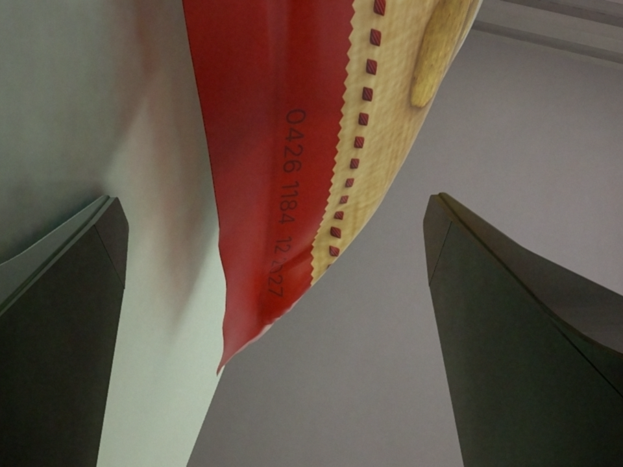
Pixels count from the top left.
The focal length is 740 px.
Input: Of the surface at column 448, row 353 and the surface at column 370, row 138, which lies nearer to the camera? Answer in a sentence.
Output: That's the surface at column 448, row 353.
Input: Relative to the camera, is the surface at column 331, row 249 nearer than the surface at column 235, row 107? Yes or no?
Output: no
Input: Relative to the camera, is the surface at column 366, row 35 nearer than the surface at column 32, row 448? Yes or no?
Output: no
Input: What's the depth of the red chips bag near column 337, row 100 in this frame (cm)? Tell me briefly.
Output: 15.6 cm from the camera.
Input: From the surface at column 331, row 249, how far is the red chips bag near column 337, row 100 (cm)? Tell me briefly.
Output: Looks like 5.7 cm.
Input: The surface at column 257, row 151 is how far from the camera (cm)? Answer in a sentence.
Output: That's 15.5 cm.
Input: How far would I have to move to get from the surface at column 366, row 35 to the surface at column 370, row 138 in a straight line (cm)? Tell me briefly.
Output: Best guess: 3.2 cm.
